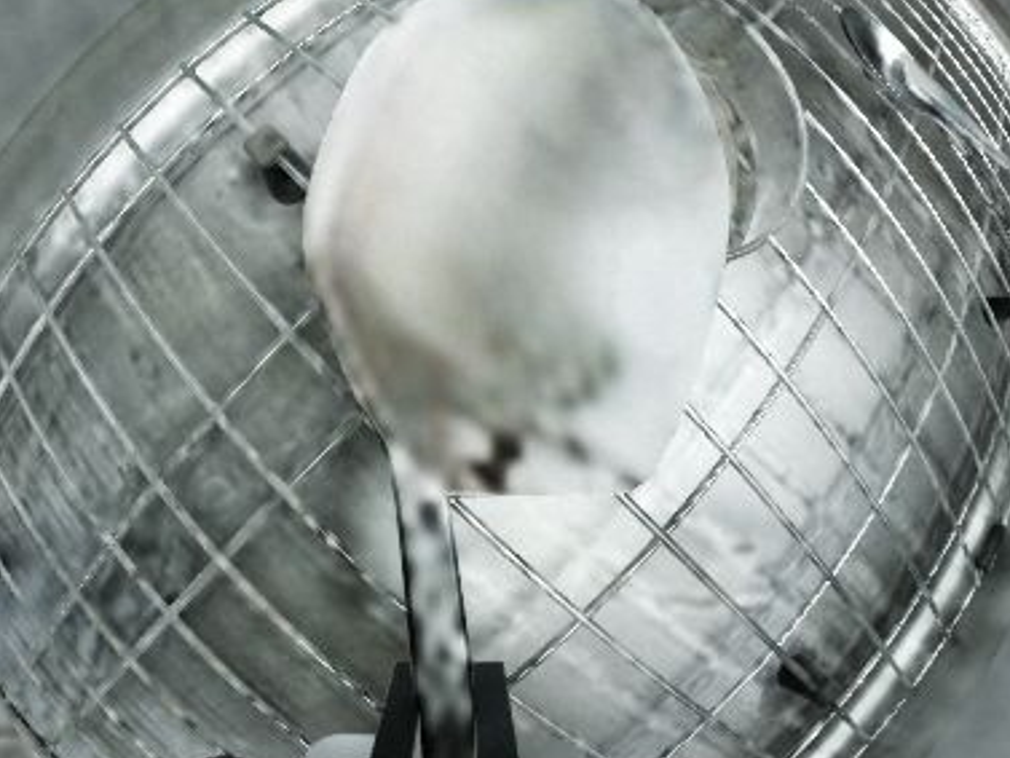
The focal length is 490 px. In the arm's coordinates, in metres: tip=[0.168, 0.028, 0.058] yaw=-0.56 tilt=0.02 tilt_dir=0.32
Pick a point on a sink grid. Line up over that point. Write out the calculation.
Sink grid: at (285, 178)
Going straight down, the gripper lands at: (450, 640)
Offset right in the image: about -0.046 m
Offset up in the image: about 0.130 m
Image right, in the arm's axes = (cos(yaw), sin(yaw)) = (cos(-0.56), sin(-0.56)) = (0.847, -0.531)
Image up, in the arm's axes = (-sin(yaw), cos(yaw)) = (0.531, 0.847)
Move = offset right * image right + offset up * image up = -0.046 * (0.847, -0.531) + 0.130 * (0.531, 0.847) = (0.030, 0.135) m
Target = tip + move = (0.168, 0.028) + (0.030, 0.135) = (0.198, 0.163) m
Distance to move = sqrt(0.030^2 + 0.135^2) = 0.138 m
Lined up already (within 0.02 m)? 0.138 >= 0.02, so no
